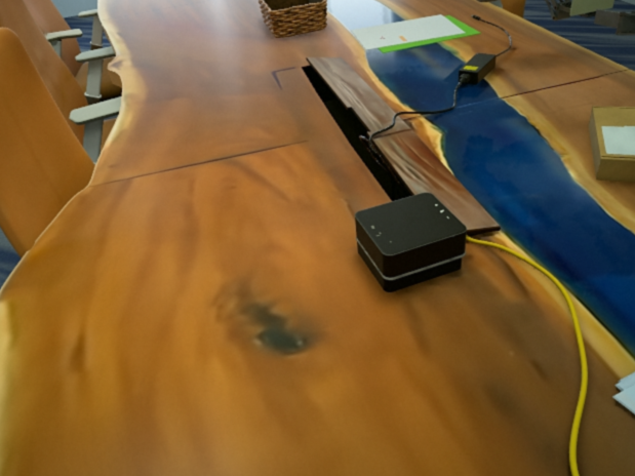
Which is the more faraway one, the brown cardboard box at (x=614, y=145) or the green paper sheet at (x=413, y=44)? green paper sheet
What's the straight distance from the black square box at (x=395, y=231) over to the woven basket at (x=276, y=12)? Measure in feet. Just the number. 4.0
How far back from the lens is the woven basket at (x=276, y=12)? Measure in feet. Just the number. 5.7
